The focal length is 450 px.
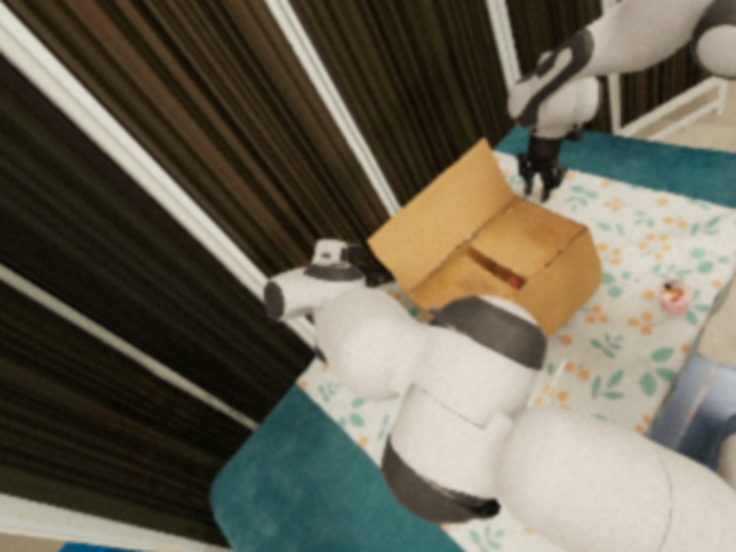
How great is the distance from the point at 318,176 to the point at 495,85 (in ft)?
2.20

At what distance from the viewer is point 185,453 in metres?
1.36

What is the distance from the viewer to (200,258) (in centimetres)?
106.1

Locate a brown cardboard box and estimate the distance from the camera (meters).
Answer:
(504,225), 0.991 meters

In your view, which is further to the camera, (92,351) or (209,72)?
(92,351)

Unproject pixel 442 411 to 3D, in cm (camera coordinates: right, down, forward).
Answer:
(6.8, 11.8, 40.5)

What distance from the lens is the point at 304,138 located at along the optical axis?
1.27 metres

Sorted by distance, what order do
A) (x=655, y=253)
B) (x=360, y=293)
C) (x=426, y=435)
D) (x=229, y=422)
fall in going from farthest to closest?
(x=229, y=422) > (x=655, y=253) > (x=360, y=293) > (x=426, y=435)

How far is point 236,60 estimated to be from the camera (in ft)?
3.45

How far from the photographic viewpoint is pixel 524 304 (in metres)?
0.88

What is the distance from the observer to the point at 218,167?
1.04 metres

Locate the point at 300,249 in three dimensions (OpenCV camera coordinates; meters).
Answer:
(-0.189, -0.081, 1.297)

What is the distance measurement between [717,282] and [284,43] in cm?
117.8

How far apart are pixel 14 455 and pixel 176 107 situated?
73.6 cm

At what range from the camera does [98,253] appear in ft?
3.45

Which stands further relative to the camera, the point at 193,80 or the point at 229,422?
the point at 229,422

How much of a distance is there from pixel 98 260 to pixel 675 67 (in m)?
2.16

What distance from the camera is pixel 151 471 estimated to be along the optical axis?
1.21m
